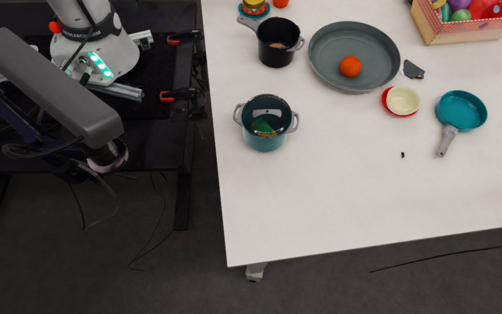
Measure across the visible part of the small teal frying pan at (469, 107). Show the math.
True size: about 10.0 cm
Edge pixels: (437, 101), (463, 132)
Size in the image = sqrt((463 - 437)^2 + (132 - 101)^2) = 40 px
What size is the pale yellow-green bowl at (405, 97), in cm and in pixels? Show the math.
True size: about 8.5 cm
Edge pixels: (386, 100), (420, 100)
Size in the image = 420 - 386 = 34 px
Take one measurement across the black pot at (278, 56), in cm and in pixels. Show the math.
True size: about 11.7 cm
Edge pixels: (257, 44), (294, 22)
Size in the image = sqrt((294 - 257)^2 + (44 - 22)^2) = 43 px
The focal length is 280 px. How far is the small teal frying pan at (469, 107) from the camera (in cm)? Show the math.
Depth = focal length * true size / size in the image = 280 * 10.0 / 40 = 70.0 cm
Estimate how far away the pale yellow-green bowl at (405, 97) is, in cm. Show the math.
Depth = focal length * true size / size in the image = 280 * 8.5 / 34 = 70.0 cm
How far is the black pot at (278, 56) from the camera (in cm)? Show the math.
Depth = focal length * true size / size in the image = 280 * 11.7 / 43 = 76.2 cm
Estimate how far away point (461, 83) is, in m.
0.78
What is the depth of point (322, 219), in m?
0.62
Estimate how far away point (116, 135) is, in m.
0.26
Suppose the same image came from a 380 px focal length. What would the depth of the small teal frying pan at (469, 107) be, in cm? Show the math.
Depth = focal length * true size / size in the image = 380 * 10.0 / 40 = 95.0 cm
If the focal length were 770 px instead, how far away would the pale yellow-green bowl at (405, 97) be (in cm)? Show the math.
Depth = focal length * true size / size in the image = 770 * 8.5 / 34 = 192.5 cm
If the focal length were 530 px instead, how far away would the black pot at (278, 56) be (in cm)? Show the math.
Depth = focal length * true size / size in the image = 530 * 11.7 / 43 = 144.2 cm
